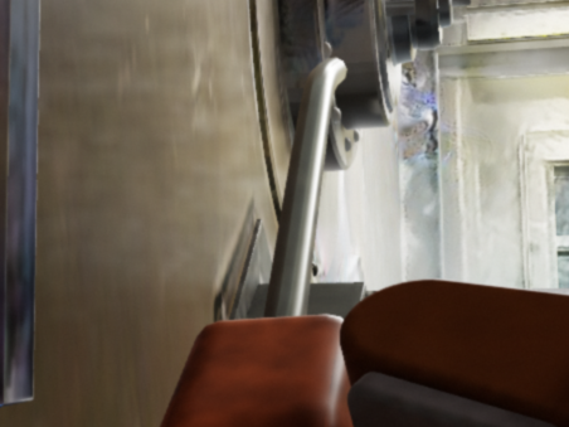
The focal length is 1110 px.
- What distance is point (426, 300) from the camera at? No need to be exact.
- About 5 inches.
- What distance is point (473, 347) from the camera at? No need to be exact.
- About 4 inches.
- What distance is the steel lathe chuck seen at (366, 25) from the camera at? No need to be exact.
- About 24 inches.
